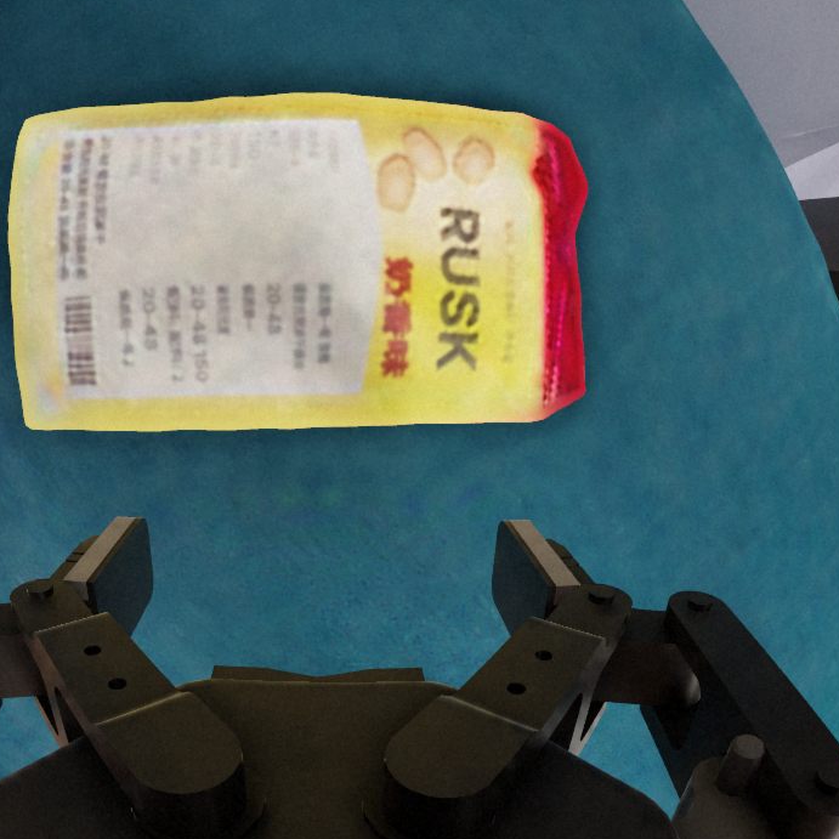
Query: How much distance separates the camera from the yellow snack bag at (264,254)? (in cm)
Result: 16 cm.
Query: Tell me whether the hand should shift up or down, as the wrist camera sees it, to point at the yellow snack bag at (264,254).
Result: Up.
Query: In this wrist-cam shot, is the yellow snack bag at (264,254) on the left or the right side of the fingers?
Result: Left.
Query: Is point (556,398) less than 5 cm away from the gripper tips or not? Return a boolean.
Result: False
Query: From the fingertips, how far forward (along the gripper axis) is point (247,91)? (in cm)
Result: 7 cm.
